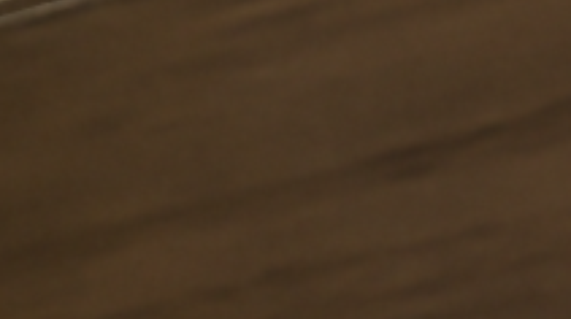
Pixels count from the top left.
In camera coordinates, point (263,87) has a depth of 5.0 inches.
In camera coordinates, point (553,163) has a depth of 5.2 inches.
In camera coordinates, point (41,144) has a depth of 5.1 inches.
In camera coordinates, point (566,195) has a depth of 5.2 inches.
In camera coordinates, point (247,247) has a depth of 5.3 inches.
In camera coordinates, point (312,44) has a depth of 4.9 inches.
